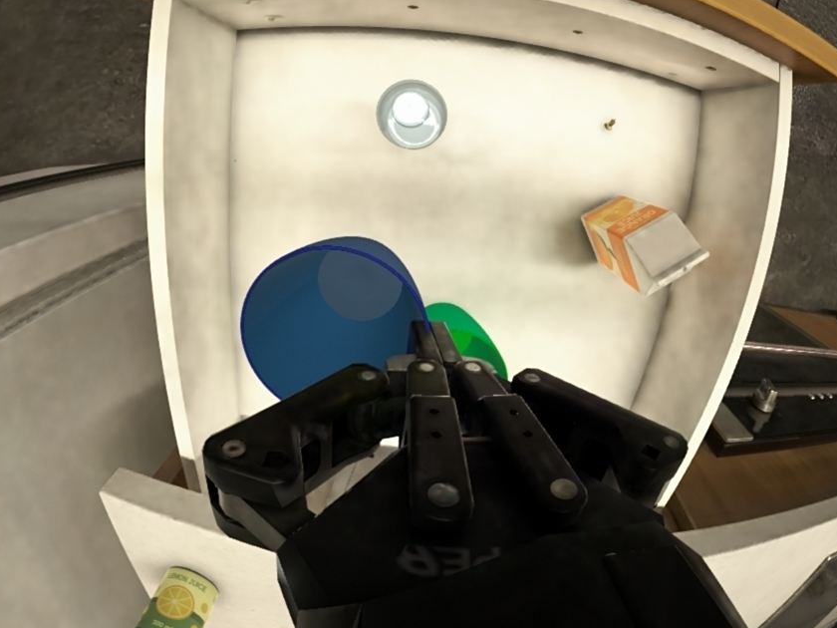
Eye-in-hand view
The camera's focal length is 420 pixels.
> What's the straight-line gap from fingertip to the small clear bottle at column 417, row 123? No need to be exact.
Around 0.09m to the small clear bottle at column 417, row 123.
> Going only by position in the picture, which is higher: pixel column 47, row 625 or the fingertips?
In the picture, the fingertips appear higher than pixel column 47, row 625.
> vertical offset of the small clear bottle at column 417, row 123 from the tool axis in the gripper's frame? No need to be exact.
Go 0.09m up.
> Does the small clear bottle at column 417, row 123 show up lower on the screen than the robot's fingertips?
No.
